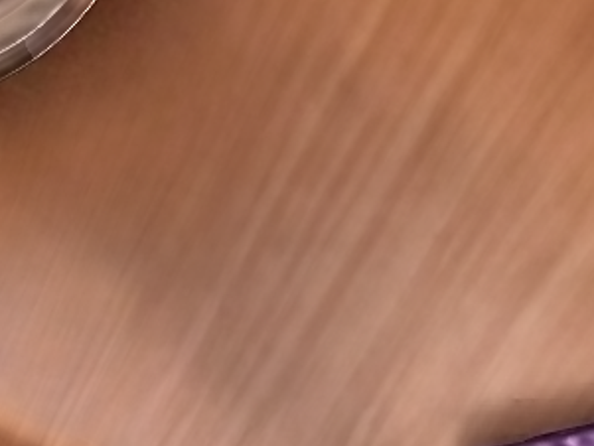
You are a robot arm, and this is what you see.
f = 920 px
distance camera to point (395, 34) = 18.4 cm
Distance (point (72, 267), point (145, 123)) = 3.6 cm
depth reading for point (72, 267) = 20.4 cm
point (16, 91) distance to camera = 19.6 cm
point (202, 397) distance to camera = 20.8 cm
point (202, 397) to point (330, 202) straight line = 5.4 cm
